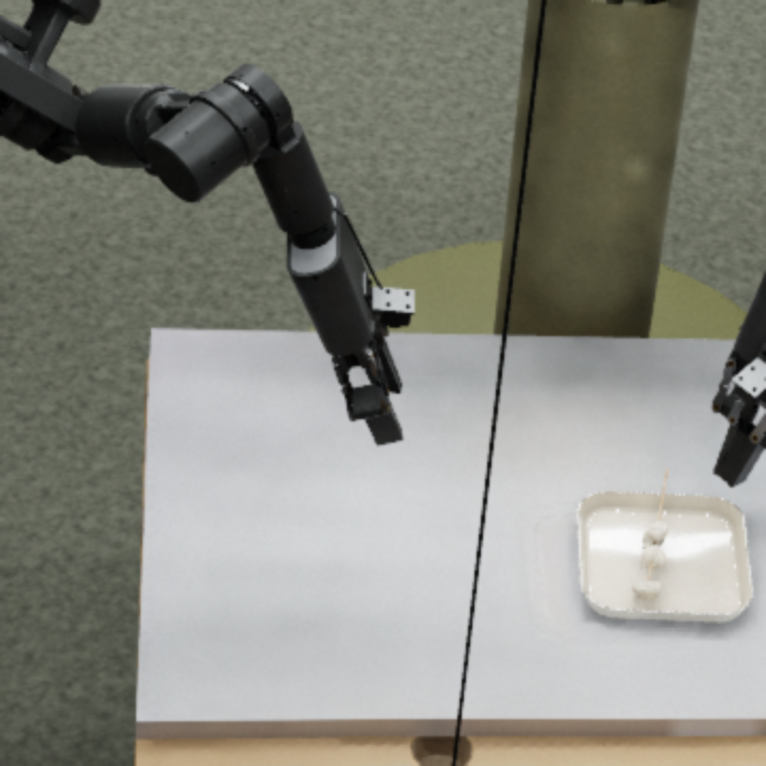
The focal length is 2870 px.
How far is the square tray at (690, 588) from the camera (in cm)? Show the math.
Actual size ≈ 15.1 cm
Edges: (578, 556), (748, 556)
Apparent size = 748 - 578 = 170 px
Distance from the camera = focal length · actual size / apparent size = 2870 · 15.1 / 170 = 254.9 cm
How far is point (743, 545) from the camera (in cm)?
254.7
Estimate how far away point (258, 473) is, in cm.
256.4
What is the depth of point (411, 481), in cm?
258.0
